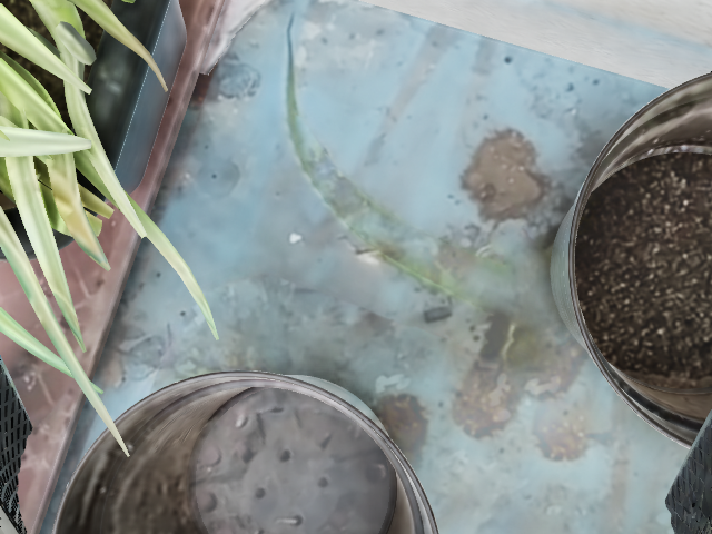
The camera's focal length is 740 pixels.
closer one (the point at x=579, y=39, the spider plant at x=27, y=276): spider plant at x=27, y=276
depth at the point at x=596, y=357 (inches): 11.3
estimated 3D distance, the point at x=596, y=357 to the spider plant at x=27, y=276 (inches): 8.5
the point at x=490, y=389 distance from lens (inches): 16.9
